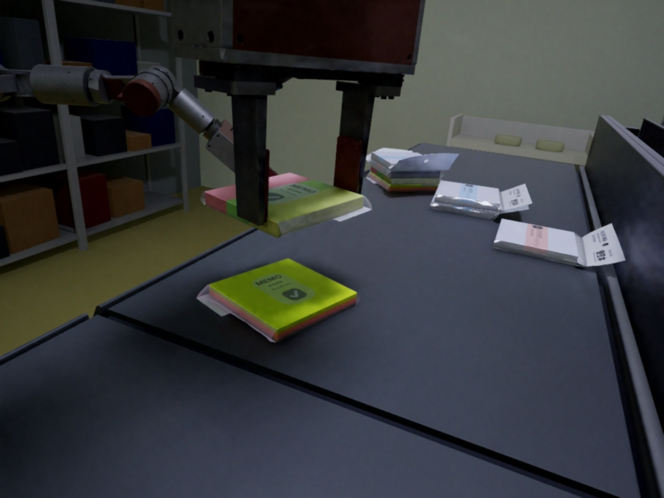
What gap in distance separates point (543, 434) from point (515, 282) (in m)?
0.186

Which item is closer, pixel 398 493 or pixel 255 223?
pixel 398 493

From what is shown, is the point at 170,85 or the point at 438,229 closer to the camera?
the point at 438,229

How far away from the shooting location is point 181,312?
0.318m

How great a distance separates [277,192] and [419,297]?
0.457ft

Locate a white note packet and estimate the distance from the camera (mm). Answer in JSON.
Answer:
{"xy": [487, 200], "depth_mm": 560}

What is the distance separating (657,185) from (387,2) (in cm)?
27.9

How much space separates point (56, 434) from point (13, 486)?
28 mm

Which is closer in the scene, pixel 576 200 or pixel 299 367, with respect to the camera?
pixel 299 367

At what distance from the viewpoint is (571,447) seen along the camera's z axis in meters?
0.230

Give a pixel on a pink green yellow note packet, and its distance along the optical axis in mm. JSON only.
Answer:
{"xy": [293, 215], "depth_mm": 275}

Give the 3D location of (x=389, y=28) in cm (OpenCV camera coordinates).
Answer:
(3.4, -13.2, 27.7)

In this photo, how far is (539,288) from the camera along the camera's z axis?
395 millimetres

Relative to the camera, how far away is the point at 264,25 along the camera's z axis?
21.5cm

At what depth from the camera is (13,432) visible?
0.696ft

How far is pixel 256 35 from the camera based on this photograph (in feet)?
0.703

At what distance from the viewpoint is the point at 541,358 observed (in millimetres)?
299

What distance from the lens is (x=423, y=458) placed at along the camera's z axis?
21.6cm

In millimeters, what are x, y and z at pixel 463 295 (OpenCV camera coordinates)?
(107, 37, 373)
